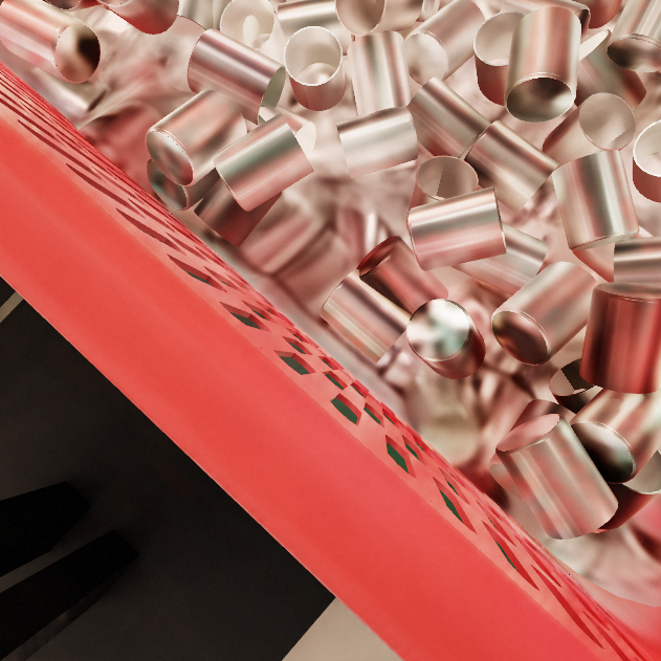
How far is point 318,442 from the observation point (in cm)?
7.2

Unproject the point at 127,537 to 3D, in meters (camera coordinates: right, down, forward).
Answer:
(-0.275, 0.280, 0.702)

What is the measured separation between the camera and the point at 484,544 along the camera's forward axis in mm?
85

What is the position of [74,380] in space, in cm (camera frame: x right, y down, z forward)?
(-36.0, 7.1, 73.2)

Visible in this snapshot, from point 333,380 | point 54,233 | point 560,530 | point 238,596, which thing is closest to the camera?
point 54,233

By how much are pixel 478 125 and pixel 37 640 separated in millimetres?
591

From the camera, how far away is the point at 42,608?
49.7 cm

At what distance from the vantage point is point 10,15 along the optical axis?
21.3 cm

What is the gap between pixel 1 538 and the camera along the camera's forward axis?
1.745 feet

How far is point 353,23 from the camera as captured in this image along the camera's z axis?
0.740 feet

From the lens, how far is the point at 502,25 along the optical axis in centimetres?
22.8

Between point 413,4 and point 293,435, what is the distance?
8.59 inches

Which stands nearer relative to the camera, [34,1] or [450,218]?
[450,218]

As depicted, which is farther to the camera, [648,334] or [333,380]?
[333,380]

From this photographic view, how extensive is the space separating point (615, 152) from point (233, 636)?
2.346 ft

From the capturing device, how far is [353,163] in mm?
230
